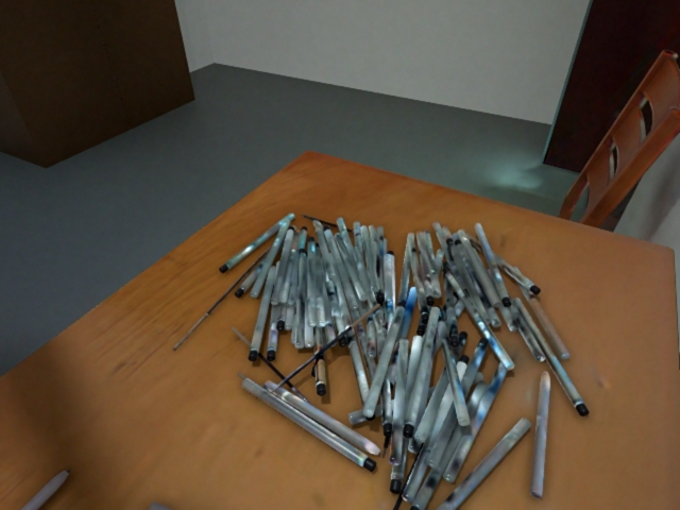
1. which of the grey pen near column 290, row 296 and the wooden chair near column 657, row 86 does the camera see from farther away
the wooden chair
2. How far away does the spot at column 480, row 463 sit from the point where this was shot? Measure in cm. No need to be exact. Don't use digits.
thirty-seven centimetres
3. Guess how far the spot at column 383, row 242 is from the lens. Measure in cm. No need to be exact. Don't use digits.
fifty-nine centimetres
